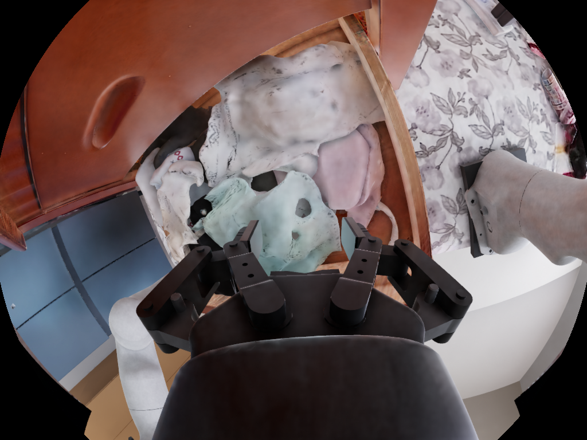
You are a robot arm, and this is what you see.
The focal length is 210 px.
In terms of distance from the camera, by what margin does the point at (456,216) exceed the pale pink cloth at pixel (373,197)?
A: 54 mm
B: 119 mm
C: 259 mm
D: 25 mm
B
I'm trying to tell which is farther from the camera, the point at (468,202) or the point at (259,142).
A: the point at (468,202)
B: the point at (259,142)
A
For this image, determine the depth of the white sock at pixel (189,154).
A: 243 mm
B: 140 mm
A
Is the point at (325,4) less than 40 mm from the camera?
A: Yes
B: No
B
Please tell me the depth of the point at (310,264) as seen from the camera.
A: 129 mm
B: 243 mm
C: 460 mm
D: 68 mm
B
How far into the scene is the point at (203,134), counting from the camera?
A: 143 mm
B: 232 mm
B
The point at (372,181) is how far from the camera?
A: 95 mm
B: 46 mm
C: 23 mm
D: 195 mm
D
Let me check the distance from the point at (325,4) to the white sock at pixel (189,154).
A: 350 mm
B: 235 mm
B
